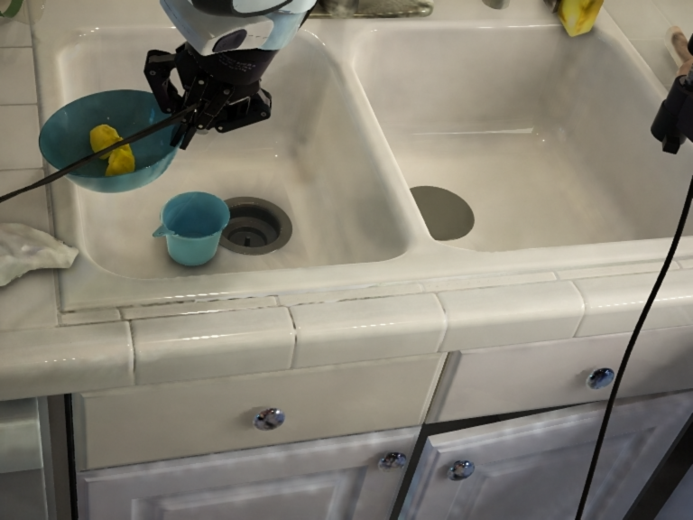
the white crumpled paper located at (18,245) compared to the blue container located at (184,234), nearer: the white crumpled paper
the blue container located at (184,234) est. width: 8.0 cm
